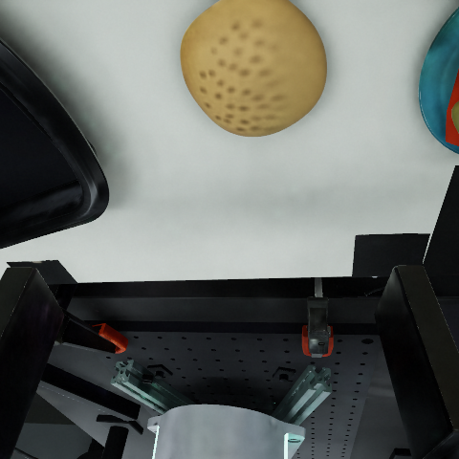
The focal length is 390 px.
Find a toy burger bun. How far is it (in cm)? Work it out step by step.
Pixel: (233, 52)
Edges: (181, 68), (327, 68)
Size in the image = 327 - 181 = 146 px
True size ≈ 6.6 cm
Depth = focal length × true size / size in the image = 390 × 6.6 / 146 = 17.6 cm
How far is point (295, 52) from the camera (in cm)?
16.8
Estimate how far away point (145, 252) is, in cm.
31.3
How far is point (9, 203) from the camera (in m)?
0.28
